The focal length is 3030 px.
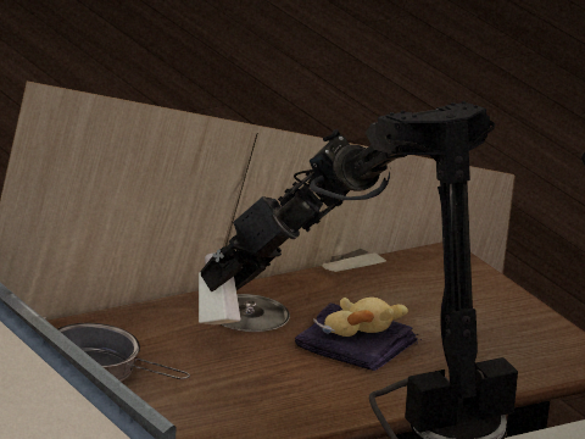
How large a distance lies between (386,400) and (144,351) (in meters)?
0.272

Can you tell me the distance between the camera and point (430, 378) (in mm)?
2957

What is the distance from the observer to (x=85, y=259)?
3332mm

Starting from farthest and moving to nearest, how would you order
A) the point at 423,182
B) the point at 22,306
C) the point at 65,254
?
the point at 423,182 > the point at 65,254 > the point at 22,306

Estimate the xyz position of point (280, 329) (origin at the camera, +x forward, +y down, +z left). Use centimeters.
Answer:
(336.1, 12.2, 1.3)

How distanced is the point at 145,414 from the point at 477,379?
332 millimetres

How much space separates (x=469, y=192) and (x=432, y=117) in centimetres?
69.1

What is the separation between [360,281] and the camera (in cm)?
348.7

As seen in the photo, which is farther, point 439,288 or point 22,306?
point 439,288

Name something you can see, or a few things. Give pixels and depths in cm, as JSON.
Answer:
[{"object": "purple folded towel", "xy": [315, 340], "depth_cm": 332.2}, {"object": "white bottle", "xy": [217, 306], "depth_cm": 321.2}, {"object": "silver pot", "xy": [112, 348], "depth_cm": 327.2}]

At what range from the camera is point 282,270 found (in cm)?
348.8

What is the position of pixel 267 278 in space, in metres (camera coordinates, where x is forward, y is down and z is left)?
(3.474, 0.068, 0.029)

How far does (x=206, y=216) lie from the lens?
339.7cm

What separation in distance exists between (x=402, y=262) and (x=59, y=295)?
439 millimetres

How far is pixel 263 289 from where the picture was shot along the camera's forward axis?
11.312 ft

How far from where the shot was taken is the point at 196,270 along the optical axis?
11.224 feet

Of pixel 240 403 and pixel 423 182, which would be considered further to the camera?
pixel 423 182

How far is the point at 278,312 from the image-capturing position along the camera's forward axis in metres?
3.393
